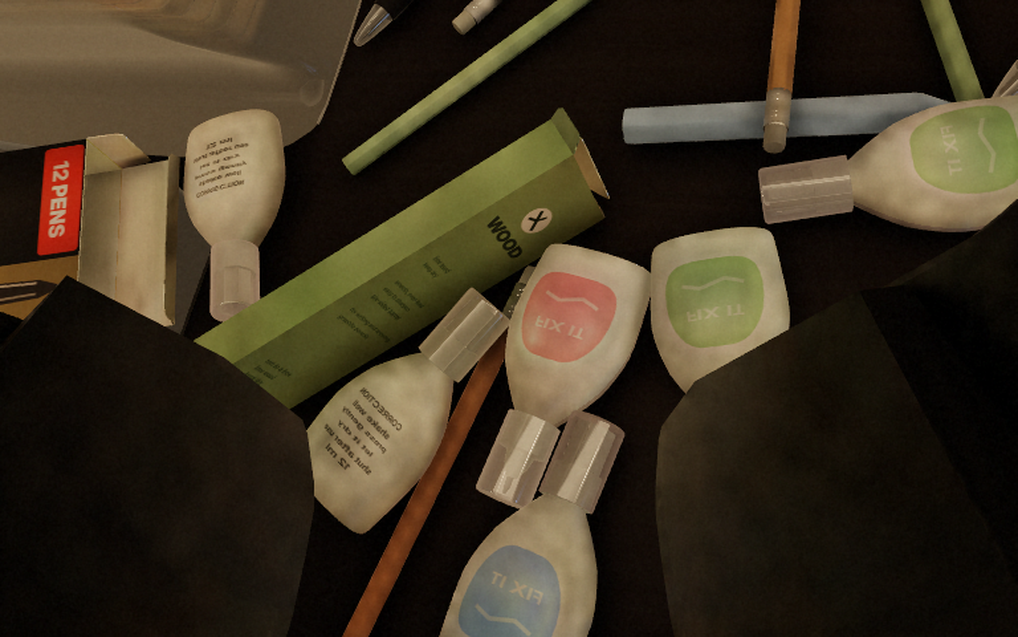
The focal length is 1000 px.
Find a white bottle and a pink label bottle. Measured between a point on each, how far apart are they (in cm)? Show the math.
White bottle: at (383, 409), depth ≈ 29.4 cm
Pink label bottle: at (575, 336), depth ≈ 28.6 cm
Difference across the image ≈ 6.0 cm
Depth difference = 29.4 - 28.6 = 0.8 cm
Distance = √(difference across the image² + depth difference²) = √(6.0² + 0.8²) = 6.1 cm
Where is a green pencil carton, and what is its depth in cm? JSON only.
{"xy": [333, 333], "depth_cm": 30.5}
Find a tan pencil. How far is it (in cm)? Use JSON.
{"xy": [471, 12], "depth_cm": 36.2}
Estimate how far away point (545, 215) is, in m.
0.304
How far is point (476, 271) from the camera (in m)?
0.312
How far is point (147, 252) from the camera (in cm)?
35.7
